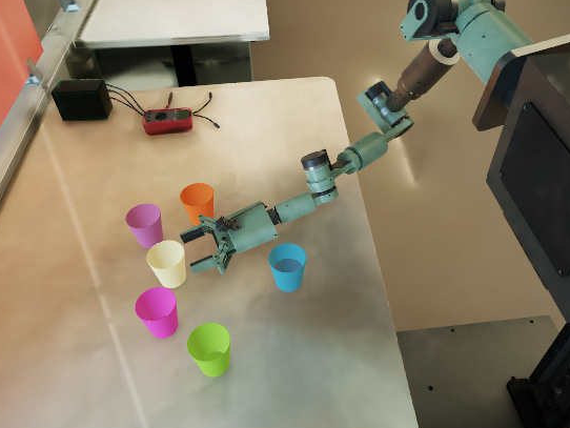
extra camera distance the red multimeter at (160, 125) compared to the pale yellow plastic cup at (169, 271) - 41 cm
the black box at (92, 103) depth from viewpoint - 148 cm
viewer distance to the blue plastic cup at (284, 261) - 107 cm
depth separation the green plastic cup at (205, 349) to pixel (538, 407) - 23 cm
